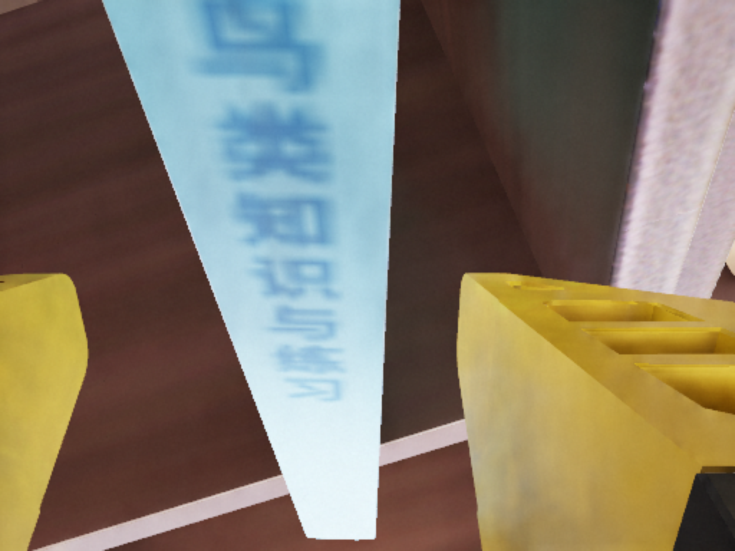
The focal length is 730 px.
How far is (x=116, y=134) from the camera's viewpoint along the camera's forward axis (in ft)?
1.041

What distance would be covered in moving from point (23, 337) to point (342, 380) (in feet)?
0.139

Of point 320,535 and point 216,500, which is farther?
point 216,500

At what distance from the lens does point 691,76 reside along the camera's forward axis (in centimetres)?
11.5

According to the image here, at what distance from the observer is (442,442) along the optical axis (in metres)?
0.234

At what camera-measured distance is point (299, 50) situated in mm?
51

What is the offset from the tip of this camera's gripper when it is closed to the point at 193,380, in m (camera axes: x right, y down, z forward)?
(-0.046, 0.031, 0.153)

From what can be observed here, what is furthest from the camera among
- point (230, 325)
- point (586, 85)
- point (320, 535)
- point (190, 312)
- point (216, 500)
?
point (190, 312)

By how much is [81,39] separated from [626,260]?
30.0cm

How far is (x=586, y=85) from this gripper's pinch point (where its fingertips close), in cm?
8.5

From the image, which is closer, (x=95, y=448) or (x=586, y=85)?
(x=586, y=85)

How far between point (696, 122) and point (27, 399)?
4.42 inches

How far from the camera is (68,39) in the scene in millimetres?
359

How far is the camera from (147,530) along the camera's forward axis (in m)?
0.236

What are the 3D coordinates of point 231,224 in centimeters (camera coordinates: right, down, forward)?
(-1.3, -0.5, 7.0)

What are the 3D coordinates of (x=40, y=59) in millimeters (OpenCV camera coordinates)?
(-159, -105, 355)

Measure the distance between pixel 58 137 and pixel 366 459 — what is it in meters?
0.250

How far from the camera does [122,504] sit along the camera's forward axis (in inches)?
9.07

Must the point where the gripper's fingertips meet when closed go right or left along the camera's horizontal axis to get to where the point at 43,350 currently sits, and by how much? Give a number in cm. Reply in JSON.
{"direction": "left", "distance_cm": 2.5}

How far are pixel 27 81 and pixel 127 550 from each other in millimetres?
422

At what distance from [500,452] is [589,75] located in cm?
9.2

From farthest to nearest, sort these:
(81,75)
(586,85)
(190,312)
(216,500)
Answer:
(81,75)
(190,312)
(216,500)
(586,85)

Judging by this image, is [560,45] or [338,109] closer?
[338,109]

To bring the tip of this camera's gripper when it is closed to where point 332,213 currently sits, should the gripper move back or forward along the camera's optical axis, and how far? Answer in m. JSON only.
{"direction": "back", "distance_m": 0.027}

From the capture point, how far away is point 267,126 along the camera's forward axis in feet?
0.190

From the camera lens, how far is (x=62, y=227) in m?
0.296

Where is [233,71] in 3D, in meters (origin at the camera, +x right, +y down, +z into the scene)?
(-0.010, -0.015, 0.053)
